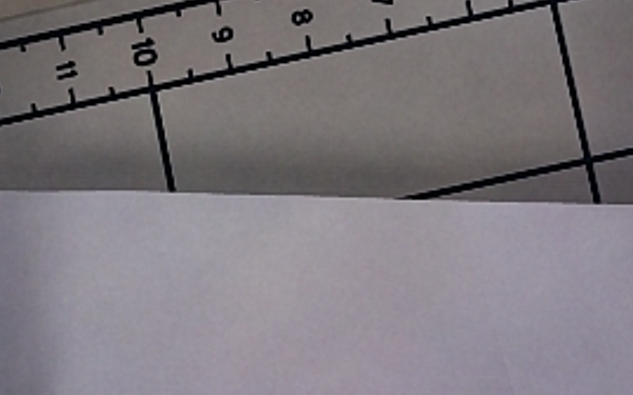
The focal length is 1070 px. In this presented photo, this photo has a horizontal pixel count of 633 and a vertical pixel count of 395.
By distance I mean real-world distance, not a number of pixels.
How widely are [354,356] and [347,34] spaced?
3.9 centimetres

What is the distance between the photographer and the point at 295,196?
5.03 inches

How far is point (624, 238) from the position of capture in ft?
0.407

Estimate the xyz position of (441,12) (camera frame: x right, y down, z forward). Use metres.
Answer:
(0.015, -0.022, 0.132)

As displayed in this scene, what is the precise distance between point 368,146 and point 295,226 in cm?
1.3

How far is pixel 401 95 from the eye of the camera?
0.131 metres

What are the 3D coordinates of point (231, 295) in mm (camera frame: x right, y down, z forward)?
(-10, 12, 127)

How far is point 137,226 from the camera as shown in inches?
5.08

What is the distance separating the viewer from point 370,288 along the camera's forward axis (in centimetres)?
12.6

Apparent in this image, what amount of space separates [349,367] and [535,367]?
22 millimetres

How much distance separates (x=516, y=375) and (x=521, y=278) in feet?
0.037

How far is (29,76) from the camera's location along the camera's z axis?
13.5 cm

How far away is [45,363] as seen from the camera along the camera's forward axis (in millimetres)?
128

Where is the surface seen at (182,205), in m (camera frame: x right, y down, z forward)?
(-0.016, 0.001, 0.129)

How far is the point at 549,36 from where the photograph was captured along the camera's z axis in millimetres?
130

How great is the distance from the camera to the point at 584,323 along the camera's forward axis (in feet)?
0.406

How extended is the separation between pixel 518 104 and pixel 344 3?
25 millimetres
